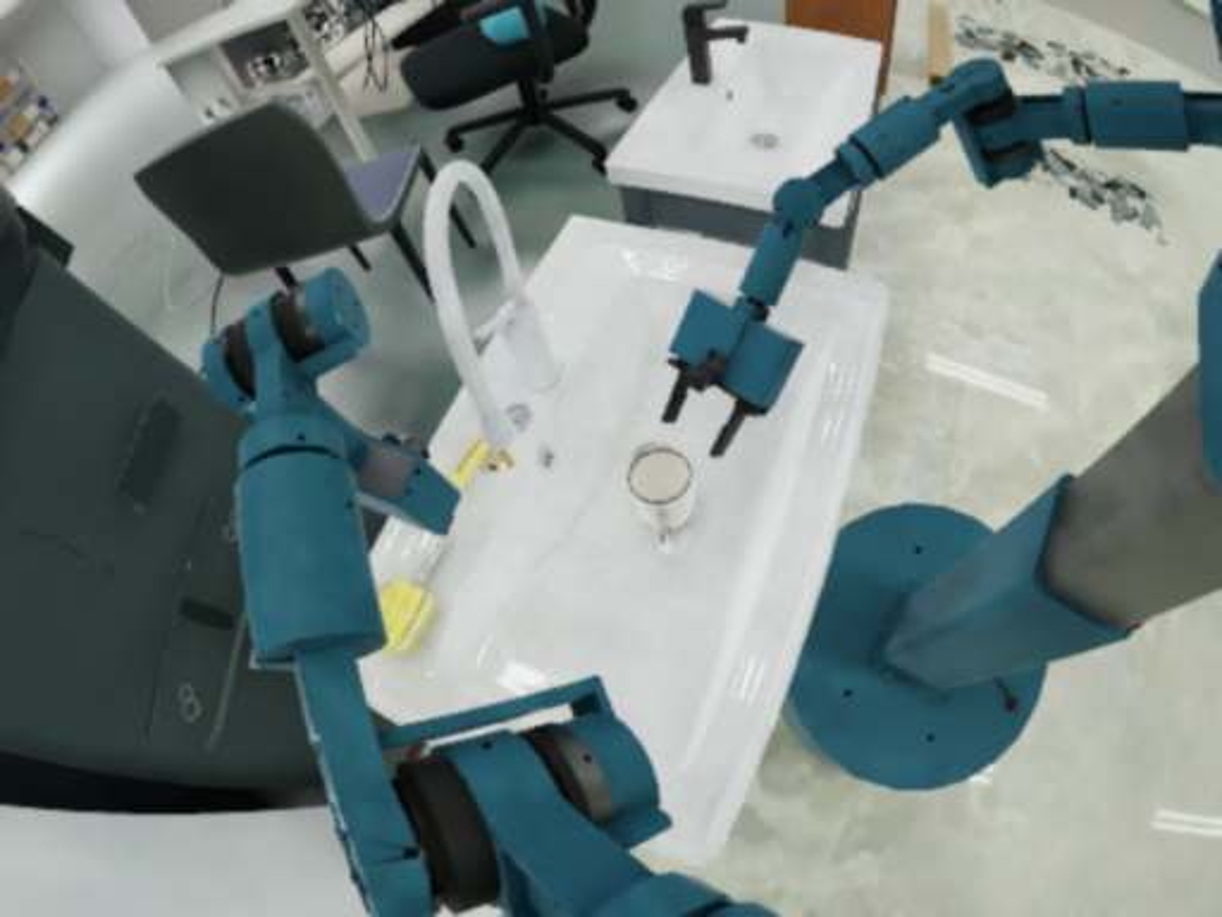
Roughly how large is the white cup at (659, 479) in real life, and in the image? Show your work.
True span ≈ 10.2 cm
Edges: (646, 453), (682, 525)
Span in pixels = √((682 - 646)² + (525 - 453)²) = 80 px
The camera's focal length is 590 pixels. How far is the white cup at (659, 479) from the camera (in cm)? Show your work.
Distance = focal length × true span / span in pixels = 590 × 10.2 / 80 = 75.2 cm
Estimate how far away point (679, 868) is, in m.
1.065
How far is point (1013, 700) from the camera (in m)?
0.852
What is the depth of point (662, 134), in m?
0.921
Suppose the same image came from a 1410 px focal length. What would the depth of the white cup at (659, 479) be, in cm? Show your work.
Distance = focal length × true span / span in pixels = 1410 × 10.2 / 80 = 179.8 cm
